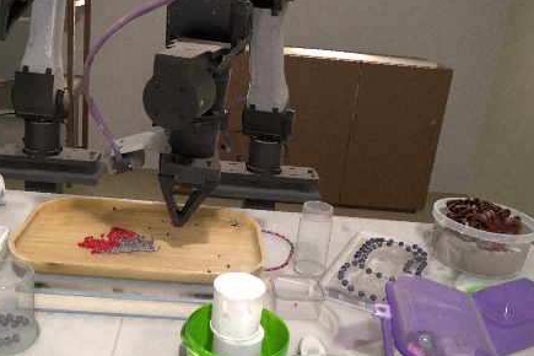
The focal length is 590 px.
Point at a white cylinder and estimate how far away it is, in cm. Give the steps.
Position in the image: (231, 289)
Edges: (234, 341), (240, 272)
Span in the image = sqrt((240 - 234)**2 + (341 - 272)**2) = 69 px
True span ~ 6.4 cm
Depth = focal length * true span / span in the image = 590 * 6.4 / 69 = 54.7 cm
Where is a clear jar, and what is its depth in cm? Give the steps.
Position in the image: (314, 221)
Edges: (297, 236), (330, 241)
Span in the image = sqrt((330 - 297)**2 + (241 - 236)**2) = 33 px
True span ~ 4.3 cm
Depth = focal length * true span / span in the image = 590 * 4.3 / 33 = 76.9 cm
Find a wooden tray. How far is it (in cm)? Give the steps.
Position in the image: (46, 235)
Edges: (16, 232), (264, 249)
Span in the image = sqrt((264 - 16)**2 + (249 - 232)**2) = 249 px
True span ~ 31.9 cm
Depth = focal length * true span / span in the image = 590 * 31.9 / 249 = 75.6 cm
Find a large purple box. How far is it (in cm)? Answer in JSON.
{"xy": [414, 303], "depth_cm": 54.6}
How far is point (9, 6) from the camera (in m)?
0.714
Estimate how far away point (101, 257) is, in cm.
71.4
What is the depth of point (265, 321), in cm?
59.9
